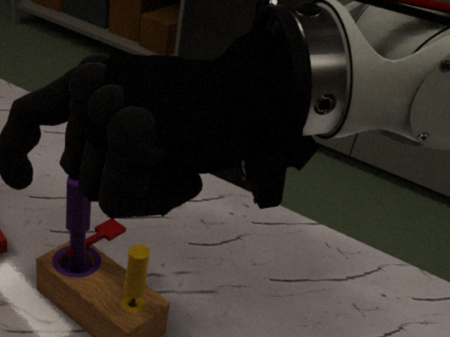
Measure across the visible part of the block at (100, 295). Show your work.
Physical size ≈ 6.9 cm
Opposite edges: (77, 323), (124, 268)
Size in pixels = √((124 − 77)² + (323 − 268)²) = 72 px
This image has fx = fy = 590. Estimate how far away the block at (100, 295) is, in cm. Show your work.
Distance from the camera = focal length × physical size / size in pixels = 590 × 6.9 / 72 = 56.5 cm
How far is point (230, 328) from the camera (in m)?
0.603
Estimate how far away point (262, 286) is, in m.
0.660
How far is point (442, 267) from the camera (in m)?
1.890
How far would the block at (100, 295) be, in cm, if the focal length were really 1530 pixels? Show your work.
Distance from the camera = focal length × physical size / size in pixels = 1530 × 6.9 / 72 = 146.6 cm
